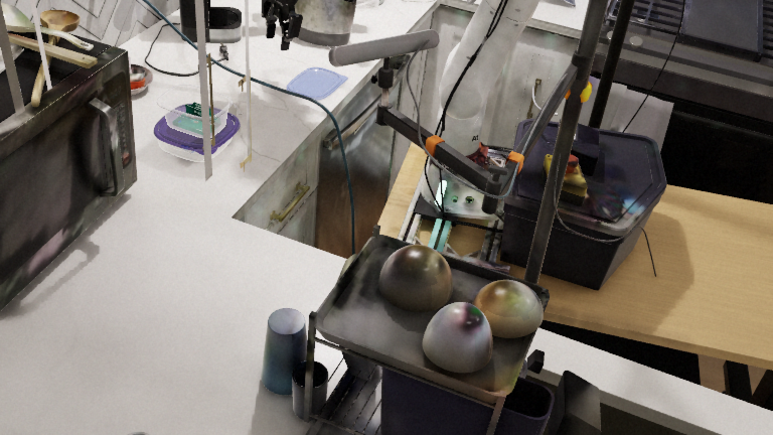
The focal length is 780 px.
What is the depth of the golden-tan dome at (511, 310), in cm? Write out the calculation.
Actual span ≈ 9.1 cm
Opposite edges: (492, 281), (527, 334)
Span in pixels = √((527 − 492)² + (334 − 281)²) = 64 px
Distance from the camera = focal length × actual span / span in pixels = 780 × 9.1 / 64 = 110.9 cm
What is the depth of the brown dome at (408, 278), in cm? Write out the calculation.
Actual span ≈ 10.7 cm
Opposite edges: (379, 278), (452, 278)
Span in pixels = 452 − 379 = 73 px
Distance from the camera = focal length × actual span / span in pixels = 780 × 10.7 / 73 = 114.3 cm
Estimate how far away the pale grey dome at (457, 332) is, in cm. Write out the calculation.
Actual span ≈ 9.2 cm
Opposite edges: (457, 302), (457, 372)
Span in pixels = 372 − 302 = 70 px
Distance from the camera = focal length × actual span / span in pixels = 780 × 9.2 / 70 = 102.5 cm
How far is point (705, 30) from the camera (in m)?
2.49
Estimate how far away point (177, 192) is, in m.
1.65
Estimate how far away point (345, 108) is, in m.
2.11
